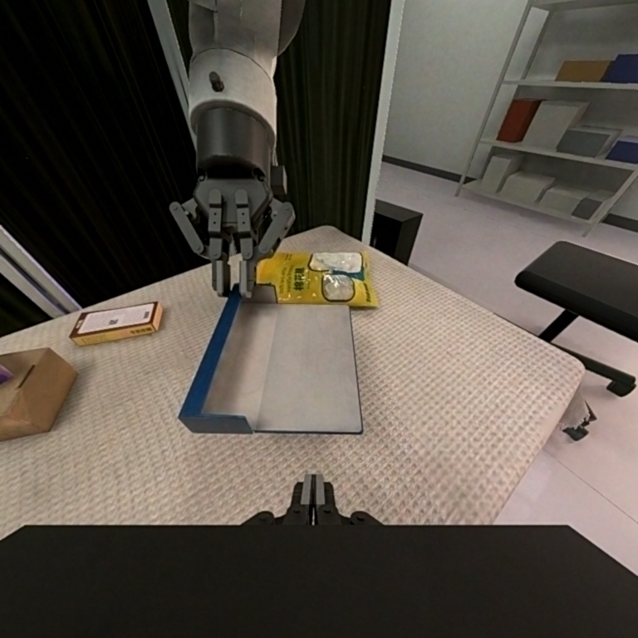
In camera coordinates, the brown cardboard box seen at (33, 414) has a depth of 0.274m.
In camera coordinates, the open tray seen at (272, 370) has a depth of 0.237m.
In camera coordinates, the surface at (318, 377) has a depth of 0.232m.
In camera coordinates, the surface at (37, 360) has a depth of 0.294m.
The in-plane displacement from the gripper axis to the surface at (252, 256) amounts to 0.066m left and 0.197m up.
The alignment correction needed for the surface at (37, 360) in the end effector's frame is 0.334m left and 0.086m up.
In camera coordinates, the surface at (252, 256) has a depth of 0.256m.
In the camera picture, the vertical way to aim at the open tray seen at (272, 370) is up.
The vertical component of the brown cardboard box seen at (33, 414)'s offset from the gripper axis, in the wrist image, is 0.026m up.
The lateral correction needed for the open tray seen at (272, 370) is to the left.
